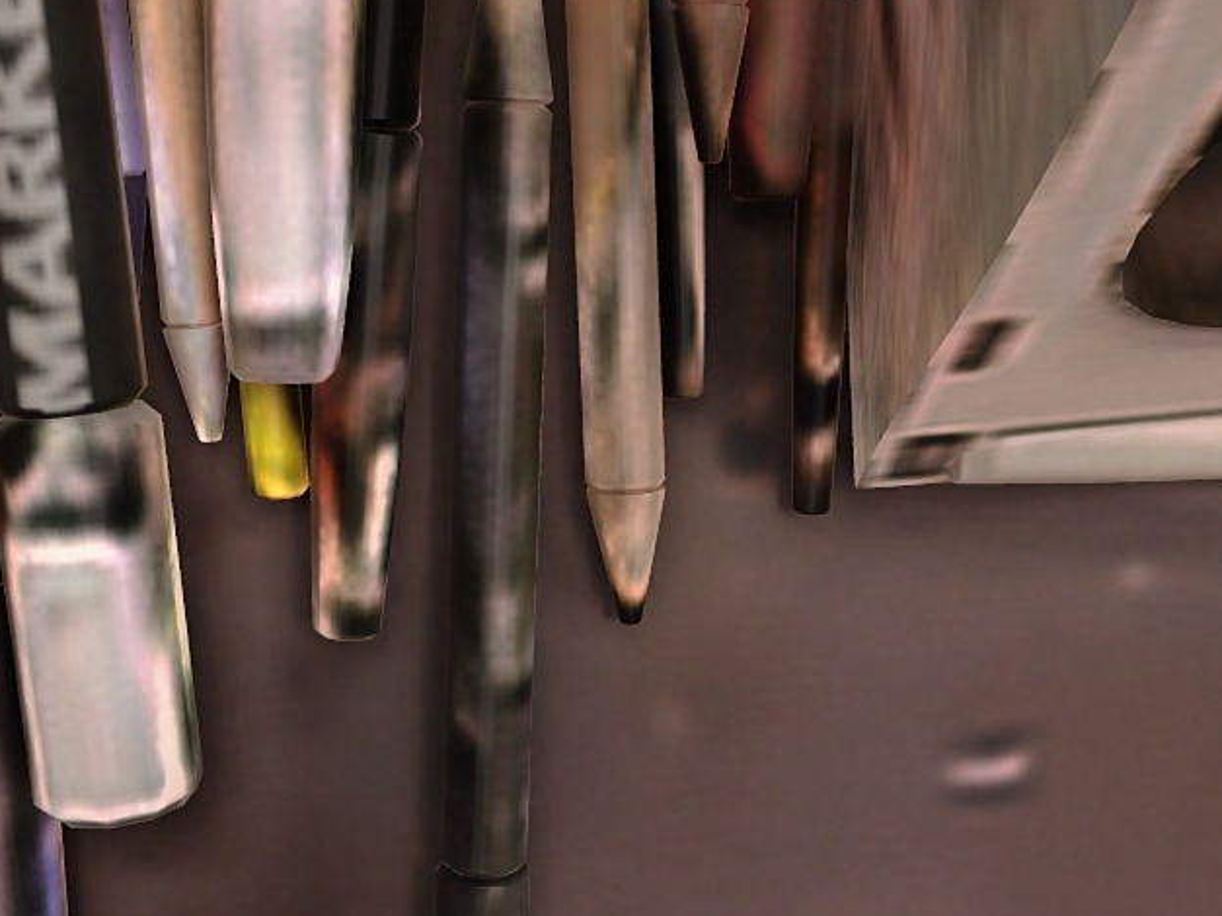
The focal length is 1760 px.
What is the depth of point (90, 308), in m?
0.167
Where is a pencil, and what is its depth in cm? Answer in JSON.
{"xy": [624, 217], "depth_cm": 17.8}
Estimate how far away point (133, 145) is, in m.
0.177
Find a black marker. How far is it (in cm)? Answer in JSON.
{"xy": [59, 176], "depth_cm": 16.4}
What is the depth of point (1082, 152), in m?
0.115
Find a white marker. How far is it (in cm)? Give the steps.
Pixel: (314, 76)
Opposite edges: (207, 140), (360, 140)
Span in the image = 360 - 207 = 153 px
Actual span ≈ 1.5 cm
Depth = focal length × actual span / span in the image = 1760 × 1.5 / 153 = 17.3 cm
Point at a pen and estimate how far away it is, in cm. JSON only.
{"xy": [492, 293], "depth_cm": 17.8}
